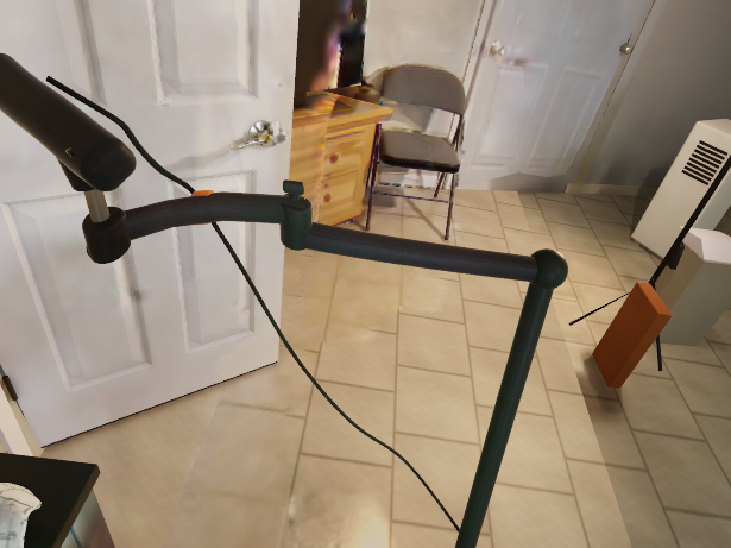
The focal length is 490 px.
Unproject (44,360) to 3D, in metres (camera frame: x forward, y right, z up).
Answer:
(1.277, -0.817, -0.223)

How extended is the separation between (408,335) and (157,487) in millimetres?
1059

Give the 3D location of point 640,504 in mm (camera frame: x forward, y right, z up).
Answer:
(1562, 904, -759)

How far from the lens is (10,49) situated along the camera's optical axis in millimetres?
882

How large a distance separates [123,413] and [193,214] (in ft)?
4.334

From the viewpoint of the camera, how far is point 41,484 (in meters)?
0.654

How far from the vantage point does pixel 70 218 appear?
110.6 centimetres

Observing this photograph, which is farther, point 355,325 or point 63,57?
point 355,325

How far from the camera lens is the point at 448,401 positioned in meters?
1.795

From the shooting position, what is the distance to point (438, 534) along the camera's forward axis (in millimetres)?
1403

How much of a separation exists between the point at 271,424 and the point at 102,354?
555 mm

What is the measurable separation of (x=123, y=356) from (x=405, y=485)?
36.36 inches

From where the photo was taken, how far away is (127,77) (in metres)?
1.005

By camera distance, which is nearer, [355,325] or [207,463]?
[207,463]

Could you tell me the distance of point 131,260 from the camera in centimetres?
125.1

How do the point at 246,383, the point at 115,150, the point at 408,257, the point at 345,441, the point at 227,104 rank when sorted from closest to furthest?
the point at 115,150 → the point at 408,257 → the point at 227,104 → the point at 345,441 → the point at 246,383

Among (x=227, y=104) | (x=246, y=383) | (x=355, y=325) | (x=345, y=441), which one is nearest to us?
(x=227, y=104)

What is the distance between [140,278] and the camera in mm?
1291

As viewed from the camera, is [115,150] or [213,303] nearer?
[115,150]

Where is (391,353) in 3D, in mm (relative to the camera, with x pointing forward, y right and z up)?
(1946, 107, -319)

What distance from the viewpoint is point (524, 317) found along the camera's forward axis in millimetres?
532

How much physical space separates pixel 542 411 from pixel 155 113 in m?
1.596

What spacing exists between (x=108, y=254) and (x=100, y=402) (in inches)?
48.92
